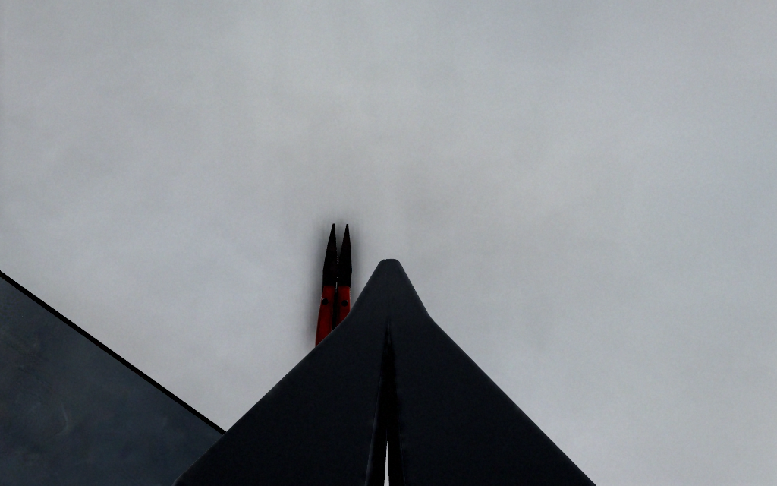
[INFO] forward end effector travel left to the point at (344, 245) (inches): 3.0
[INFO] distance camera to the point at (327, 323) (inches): 8.4
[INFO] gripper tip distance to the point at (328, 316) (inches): 4.0
